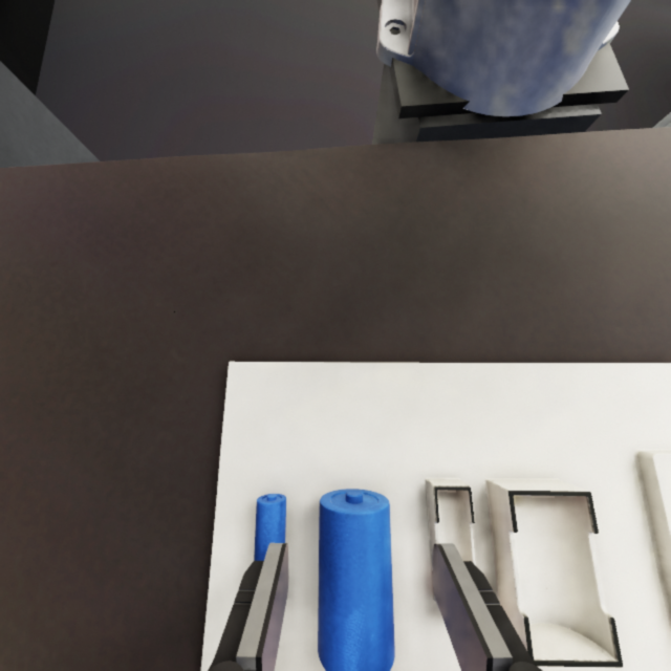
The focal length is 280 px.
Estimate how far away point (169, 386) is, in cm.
16.5
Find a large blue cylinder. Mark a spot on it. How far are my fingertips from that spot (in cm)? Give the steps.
Where the fingertips would meet: at (361, 568), depth: about 10.7 cm
Large blue cylinder: at (360, 582), depth: about 11.0 cm
Ahead = object depth - fingertip depth = 11.0 - 10.7 = 0.3 cm
Right of the fingertips: about 0.0 cm
Down from the fingertips: about 0.7 cm
Total distance = sqrt(ahead^2 + right^2 + down^2) = sqrt(0.3^2 + 0.0^2 + 0.7^2) = 0.8 cm
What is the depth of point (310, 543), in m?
0.141
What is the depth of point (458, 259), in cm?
18.3
